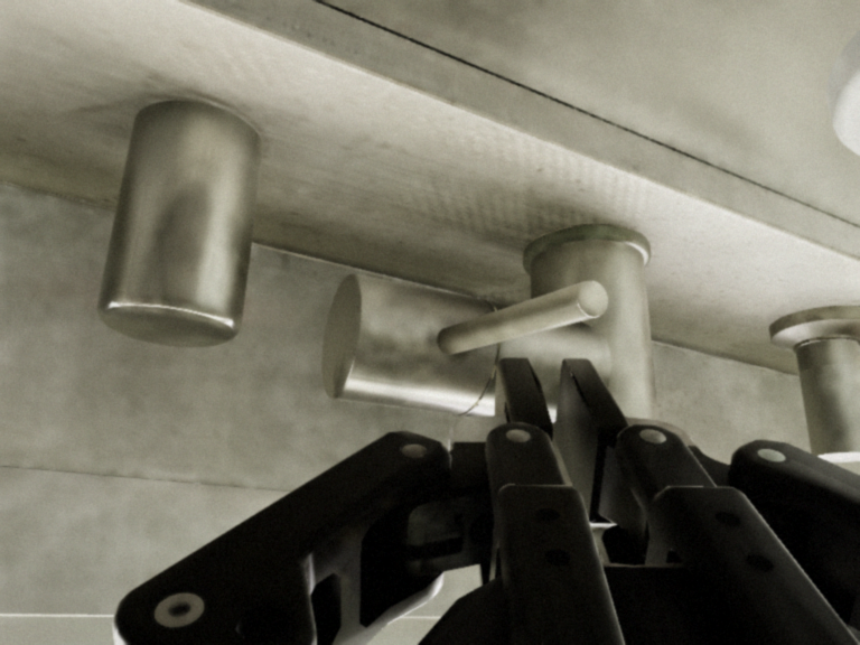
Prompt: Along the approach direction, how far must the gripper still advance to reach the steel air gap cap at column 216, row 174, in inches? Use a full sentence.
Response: Only counting the approach direction, the steel air gap cap at column 216, row 174 is forward of the fingertip plane by 2.5 in.

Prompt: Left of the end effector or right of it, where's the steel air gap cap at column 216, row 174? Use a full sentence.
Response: The steel air gap cap at column 216, row 174 is positioned to the gripper's left.

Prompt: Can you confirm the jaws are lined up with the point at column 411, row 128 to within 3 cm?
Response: no

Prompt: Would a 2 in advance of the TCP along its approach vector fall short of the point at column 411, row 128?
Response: yes

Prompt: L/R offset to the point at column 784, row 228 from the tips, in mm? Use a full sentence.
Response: I need to move sideways to line up with the point at column 784, row 228, and the move is 118 mm right.

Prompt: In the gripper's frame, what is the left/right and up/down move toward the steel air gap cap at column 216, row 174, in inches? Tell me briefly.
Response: Go 3.5 in left and 1.7 in up.

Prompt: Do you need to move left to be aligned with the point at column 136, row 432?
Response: yes

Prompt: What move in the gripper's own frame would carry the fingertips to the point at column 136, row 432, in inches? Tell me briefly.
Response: You'd move 5.3 in left, 2.1 in down and 3.2 in forward.

